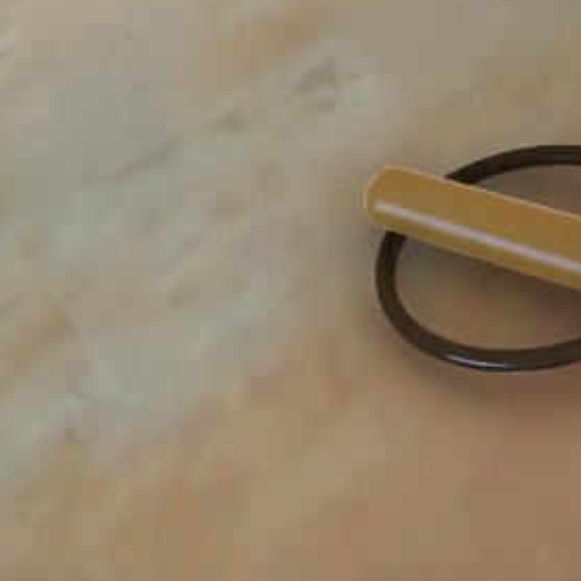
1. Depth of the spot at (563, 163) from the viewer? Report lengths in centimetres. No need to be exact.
Approx. 21 cm
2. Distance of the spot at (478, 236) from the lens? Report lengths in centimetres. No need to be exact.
Approx. 19 cm
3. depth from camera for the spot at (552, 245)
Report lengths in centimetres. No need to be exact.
Approx. 19 cm
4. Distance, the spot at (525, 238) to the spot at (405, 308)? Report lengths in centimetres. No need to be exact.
Approx. 2 cm
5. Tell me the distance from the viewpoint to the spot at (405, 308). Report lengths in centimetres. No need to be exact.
Approx. 19 cm
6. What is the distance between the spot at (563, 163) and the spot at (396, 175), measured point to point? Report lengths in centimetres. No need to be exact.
Approx. 3 cm
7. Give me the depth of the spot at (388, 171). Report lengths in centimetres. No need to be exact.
Approx. 20 cm
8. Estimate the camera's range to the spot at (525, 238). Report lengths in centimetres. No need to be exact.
Approx. 19 cm
